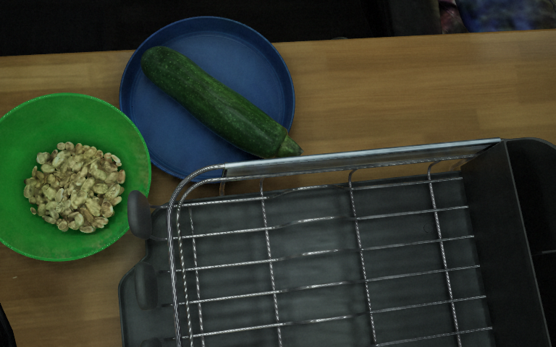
> I'm trying to tell which is farther from the camera, the drying rack at (147, 281) or the peanuts at (72, 183).
peanuts
> I'm trying to tell which is farther from the camera, pixel (366, 59) or the long cucumber at (245, 128).
pixel (366, 59)
> I'm trying to tell which is farther from the camera, pixel (359, 286) or pixel (410, 91).
pixel (410, 91)
